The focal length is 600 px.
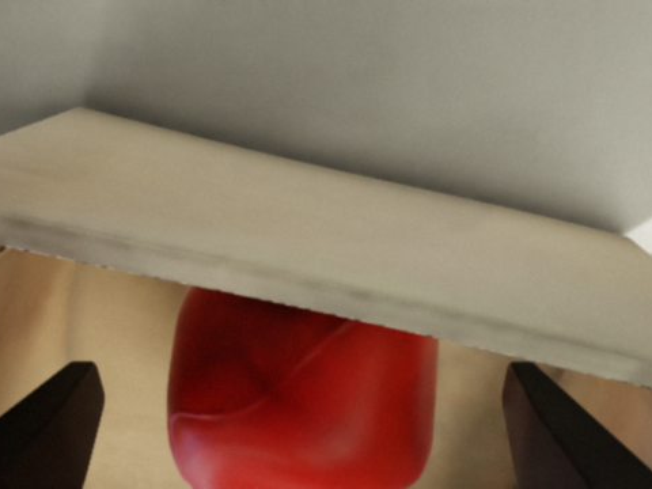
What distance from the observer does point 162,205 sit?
0.297 ft

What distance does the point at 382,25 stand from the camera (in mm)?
127

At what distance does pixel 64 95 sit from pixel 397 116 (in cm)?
7.4

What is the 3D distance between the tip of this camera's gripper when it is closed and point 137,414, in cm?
6.8

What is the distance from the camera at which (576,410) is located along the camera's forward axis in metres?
0.09

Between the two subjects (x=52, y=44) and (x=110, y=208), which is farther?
(x=52, y=44)

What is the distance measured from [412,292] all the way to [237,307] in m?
0.03

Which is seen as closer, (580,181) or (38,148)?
(38,148)

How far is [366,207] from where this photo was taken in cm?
11.5

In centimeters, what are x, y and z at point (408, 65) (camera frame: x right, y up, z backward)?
(1.8, 3.9, -12.9)

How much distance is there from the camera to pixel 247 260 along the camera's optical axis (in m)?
0.08

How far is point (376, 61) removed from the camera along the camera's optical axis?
12.9 cm

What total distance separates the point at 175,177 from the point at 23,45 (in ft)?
0.18

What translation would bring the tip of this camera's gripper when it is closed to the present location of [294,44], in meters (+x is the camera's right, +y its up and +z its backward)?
(-0.003, 0.069, -0.016)

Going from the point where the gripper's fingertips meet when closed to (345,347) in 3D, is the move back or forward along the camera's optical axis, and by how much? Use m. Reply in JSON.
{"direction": "back", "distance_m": 0.017}

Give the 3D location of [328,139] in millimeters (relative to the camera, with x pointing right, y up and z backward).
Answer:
(0, 24, -136)

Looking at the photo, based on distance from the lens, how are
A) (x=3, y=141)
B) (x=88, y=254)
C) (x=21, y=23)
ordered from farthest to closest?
1. (x=21, y=23)
2. (x=3, y=141)
3. (x=88, y=254)

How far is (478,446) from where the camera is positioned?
0.528 ft

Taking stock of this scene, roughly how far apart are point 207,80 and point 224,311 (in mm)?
58

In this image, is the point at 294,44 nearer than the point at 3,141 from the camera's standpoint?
No

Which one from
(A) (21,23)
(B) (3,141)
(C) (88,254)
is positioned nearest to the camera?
(C) (88,254)

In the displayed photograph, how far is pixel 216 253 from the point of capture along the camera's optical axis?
0.260 feet

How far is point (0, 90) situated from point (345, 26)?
0.252ft

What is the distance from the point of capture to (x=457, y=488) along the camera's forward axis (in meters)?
0.17

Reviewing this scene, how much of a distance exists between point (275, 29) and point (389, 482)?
0.09 metres

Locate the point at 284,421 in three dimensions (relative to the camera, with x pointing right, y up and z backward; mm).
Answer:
(-6, -28, -93)

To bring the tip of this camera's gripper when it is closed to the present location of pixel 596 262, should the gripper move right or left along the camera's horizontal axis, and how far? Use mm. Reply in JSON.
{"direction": "right", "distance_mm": 57}
